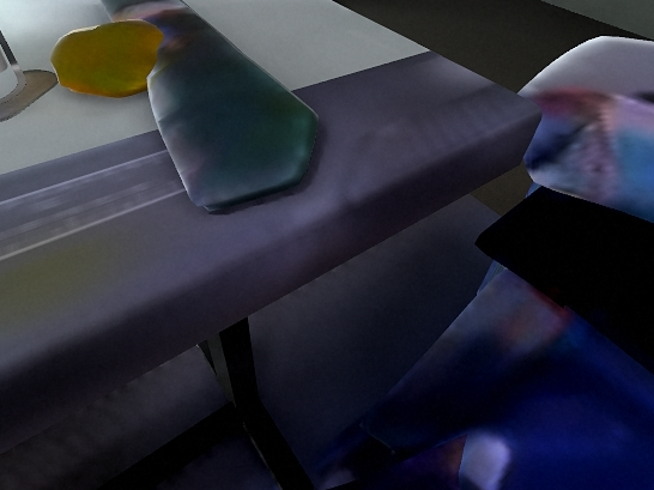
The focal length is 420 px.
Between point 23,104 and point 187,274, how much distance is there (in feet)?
0.369

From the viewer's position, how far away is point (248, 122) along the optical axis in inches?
5.71

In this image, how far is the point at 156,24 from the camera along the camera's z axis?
0.621 feet

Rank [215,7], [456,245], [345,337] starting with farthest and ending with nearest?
[456,245]
[345,337]
[215,7]

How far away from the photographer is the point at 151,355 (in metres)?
0.123

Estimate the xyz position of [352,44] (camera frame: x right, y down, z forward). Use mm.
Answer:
(14, -110, 220)

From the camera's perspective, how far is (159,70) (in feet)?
0.557

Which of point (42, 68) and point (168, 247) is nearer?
point (168, 247)

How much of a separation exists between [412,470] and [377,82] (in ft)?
0.671

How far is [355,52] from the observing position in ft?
0.702

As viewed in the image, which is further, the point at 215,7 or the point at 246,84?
the point at 215,7

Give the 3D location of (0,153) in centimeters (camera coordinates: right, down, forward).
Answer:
(-11.0, -3.1, 14.0)

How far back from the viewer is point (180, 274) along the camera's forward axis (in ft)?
0.370

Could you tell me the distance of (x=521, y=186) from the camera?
4.422 ft

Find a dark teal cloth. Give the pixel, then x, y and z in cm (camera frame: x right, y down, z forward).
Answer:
(256, 146), at (-2.3, -3.3, 13.8)

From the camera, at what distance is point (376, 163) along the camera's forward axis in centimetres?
14.9

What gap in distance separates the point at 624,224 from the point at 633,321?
6.4cm

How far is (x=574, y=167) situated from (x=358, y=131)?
138 mm
